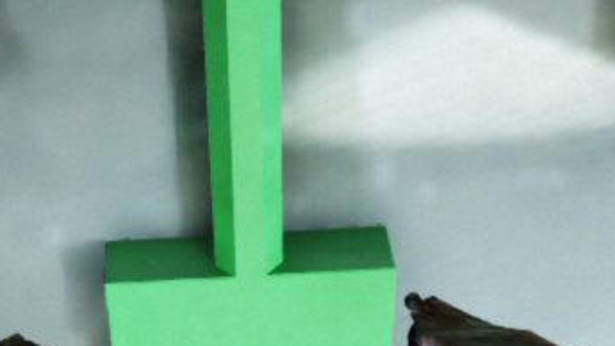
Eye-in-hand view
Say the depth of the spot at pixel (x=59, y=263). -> The z-distance from the camera to the spot at pixel (x=59, y=263) is 9.5 inches.
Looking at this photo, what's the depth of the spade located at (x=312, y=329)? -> The spade located at (x=312, y=329) sits 9.4 inches from the camera.
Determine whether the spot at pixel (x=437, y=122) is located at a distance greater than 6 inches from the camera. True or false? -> True.
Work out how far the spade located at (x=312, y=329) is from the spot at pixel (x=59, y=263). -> The segment joining the spade located at (x=312, y=329) and the spot at pixel (x=59, y=263) has a length of 1.9 inches.
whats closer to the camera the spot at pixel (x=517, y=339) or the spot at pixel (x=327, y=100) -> The spot at pixel (x=517, y=339) and the spot at pixel (x=327, y=100) differ in depth, and the closer of them is the spot at pixel (x=517, y=339).
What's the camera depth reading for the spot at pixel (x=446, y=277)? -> Looking through the camera, the spot at pixel (x=446, y=277) is about 9.9 inches away.
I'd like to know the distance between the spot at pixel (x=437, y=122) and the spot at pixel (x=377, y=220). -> Going straight from the spot at pixel (x=437, y=122) to the spot at pixel (x=377, y=220) covers 0.9 inches.
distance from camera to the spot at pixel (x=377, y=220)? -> Along the camera's viewing axis, the spot at pixel (x=377, y=220) is 9.5 inches out.
